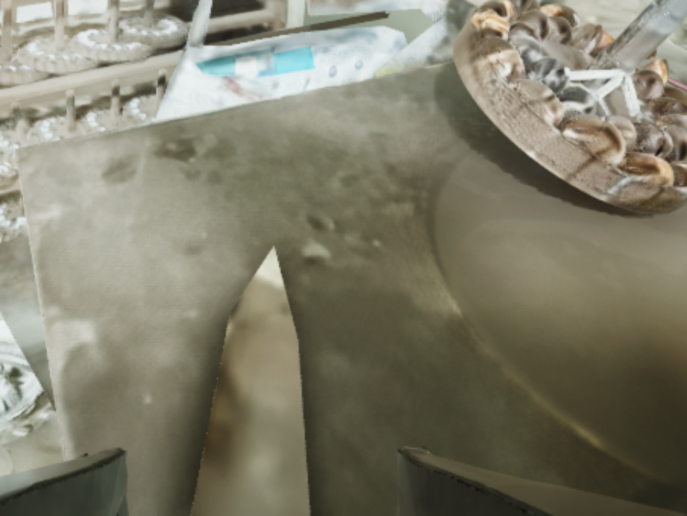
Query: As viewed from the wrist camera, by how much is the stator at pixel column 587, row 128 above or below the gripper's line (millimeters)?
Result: up: 79
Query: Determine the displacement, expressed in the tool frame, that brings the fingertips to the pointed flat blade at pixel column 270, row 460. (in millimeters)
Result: right: 2, down: 29, forward: 64
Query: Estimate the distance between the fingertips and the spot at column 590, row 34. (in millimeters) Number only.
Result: 303
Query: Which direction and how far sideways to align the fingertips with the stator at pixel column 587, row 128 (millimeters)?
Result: right: 133
